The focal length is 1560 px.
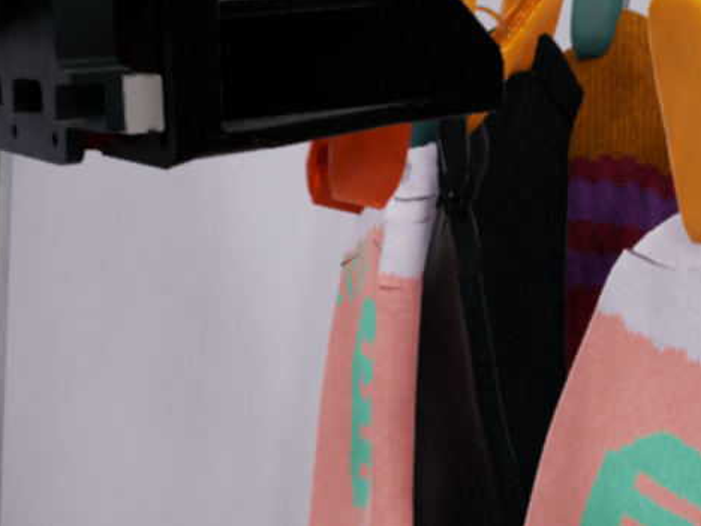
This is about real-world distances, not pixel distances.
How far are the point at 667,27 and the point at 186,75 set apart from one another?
0.302 ft

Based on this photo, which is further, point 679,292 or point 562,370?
point 562,370

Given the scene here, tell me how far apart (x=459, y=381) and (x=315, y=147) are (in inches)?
4.09

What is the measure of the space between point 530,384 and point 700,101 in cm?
22.4

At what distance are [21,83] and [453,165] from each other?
147mm

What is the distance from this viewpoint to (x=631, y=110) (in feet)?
1.710

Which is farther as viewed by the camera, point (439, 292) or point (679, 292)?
point (439, 292)

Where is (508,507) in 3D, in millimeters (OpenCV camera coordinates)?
(39, 61, 389)

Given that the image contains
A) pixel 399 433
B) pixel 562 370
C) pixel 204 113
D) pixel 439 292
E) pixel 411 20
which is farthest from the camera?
pixel 562 370

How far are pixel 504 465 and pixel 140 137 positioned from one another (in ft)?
0.535

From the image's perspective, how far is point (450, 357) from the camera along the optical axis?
41.7cm

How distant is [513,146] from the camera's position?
1.610 ft

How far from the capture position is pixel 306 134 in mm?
270

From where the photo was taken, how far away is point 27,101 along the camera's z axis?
0.265 metres

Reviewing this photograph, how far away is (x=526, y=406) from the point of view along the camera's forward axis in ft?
1.656

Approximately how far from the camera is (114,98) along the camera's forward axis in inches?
9.64

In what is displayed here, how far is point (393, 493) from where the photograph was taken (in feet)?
1.224

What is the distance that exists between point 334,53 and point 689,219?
78 mm

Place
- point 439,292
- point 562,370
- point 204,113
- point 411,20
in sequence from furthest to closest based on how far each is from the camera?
point 562,370 → point 439,292 → point 411,20 → point 204,113

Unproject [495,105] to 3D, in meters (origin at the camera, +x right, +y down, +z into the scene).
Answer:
(0.029, -0.031, 0.309)

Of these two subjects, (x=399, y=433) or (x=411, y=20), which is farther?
(x=399, y=433)

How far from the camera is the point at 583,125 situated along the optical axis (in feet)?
1.732

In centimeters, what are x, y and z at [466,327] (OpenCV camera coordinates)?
(2.9, 1.6, 39.0)
